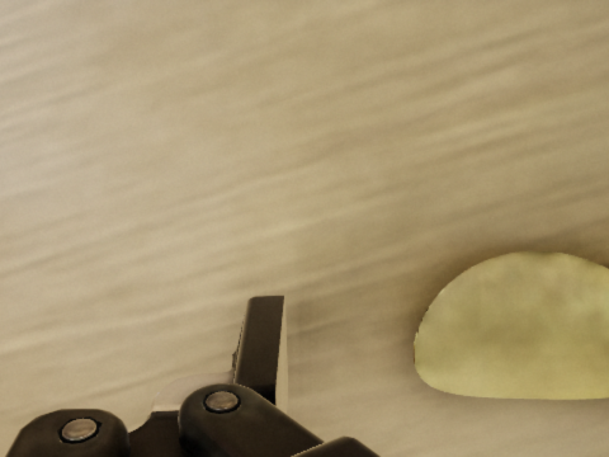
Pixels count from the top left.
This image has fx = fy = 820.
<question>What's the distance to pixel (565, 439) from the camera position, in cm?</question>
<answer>I'd say 18.3 centimetres.</answer>
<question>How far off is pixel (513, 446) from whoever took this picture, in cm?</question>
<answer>Pixel (513, 446) sits about 18.4 centimetres away.</answer>
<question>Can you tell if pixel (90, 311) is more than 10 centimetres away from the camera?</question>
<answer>yes</answer>
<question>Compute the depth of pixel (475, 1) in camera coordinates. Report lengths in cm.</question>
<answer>I'd say 15.6 centimetres.</answer>
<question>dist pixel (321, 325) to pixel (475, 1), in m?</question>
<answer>Straight line: 0.073 metres.</answer>
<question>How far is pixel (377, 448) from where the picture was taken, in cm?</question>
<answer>18.6 centimetres from the camera.</answer>
